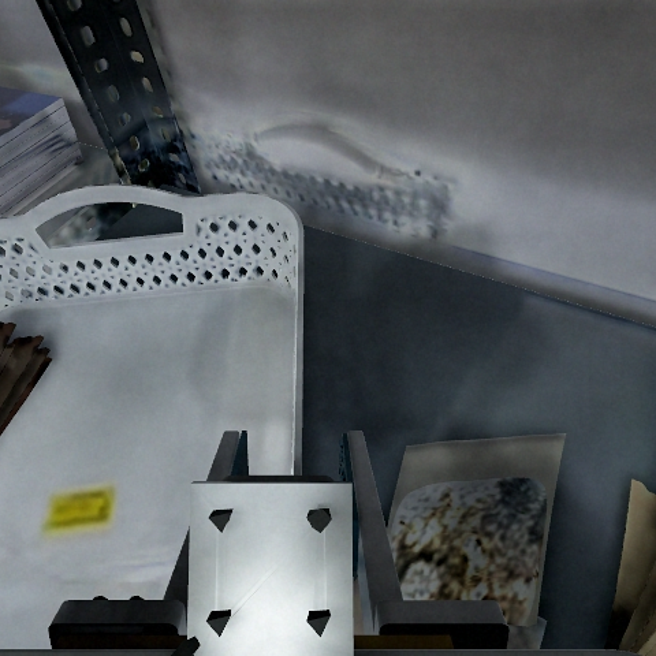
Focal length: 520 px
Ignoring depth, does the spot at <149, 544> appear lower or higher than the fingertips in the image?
Lower
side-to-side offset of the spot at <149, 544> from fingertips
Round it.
Left: 7 centimeters
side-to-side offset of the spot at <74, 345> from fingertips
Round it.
Left: 15 centimeters
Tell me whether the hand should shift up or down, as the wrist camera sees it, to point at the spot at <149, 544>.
Down
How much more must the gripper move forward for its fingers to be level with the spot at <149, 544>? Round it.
3 centimeters
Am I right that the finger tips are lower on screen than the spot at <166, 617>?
No
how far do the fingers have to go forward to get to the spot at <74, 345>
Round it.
15 centimeters
